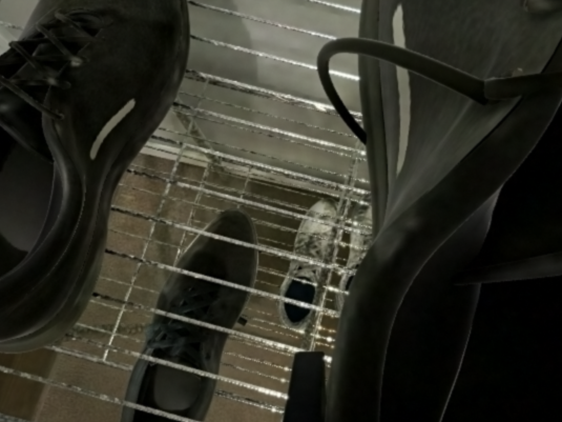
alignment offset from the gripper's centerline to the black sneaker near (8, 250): Left 214 mm, down 22 mm.
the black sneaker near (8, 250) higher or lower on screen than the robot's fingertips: Higher.
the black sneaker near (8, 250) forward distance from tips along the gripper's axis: 189 mm.
